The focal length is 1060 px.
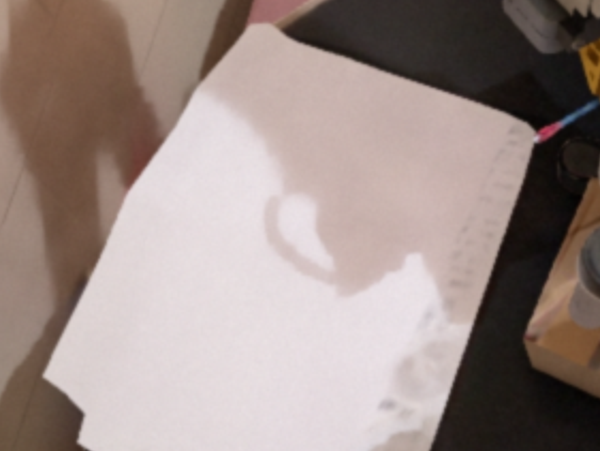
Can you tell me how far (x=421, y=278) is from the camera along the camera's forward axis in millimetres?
655

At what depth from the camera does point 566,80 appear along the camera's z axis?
27.08 inches

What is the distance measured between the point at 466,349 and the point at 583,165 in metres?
0.13

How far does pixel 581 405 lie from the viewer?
1.991 ft

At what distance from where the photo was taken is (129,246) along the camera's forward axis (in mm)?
711

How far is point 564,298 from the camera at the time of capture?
55.8 centimetres

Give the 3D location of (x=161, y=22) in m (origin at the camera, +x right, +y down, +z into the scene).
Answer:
(-0.154, -0.225, 1.170)

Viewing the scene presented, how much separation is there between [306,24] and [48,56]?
31.4 cm

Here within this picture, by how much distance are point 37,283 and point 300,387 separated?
43.5cm

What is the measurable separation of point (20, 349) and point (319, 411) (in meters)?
0.45

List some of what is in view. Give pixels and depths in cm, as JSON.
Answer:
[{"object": "white paper sheet", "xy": [340, 276], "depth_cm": 66.8}]

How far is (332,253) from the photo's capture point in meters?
0.68

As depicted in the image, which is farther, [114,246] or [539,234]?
[114,246]

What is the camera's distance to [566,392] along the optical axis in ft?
2.00

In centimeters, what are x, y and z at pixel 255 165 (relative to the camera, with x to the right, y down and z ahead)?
(-3.0, -4.0, 71.2)

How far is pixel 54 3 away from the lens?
3.138ft

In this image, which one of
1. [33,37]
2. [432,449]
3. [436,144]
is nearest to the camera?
[432,449]

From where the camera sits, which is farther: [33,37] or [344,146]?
[33,37]
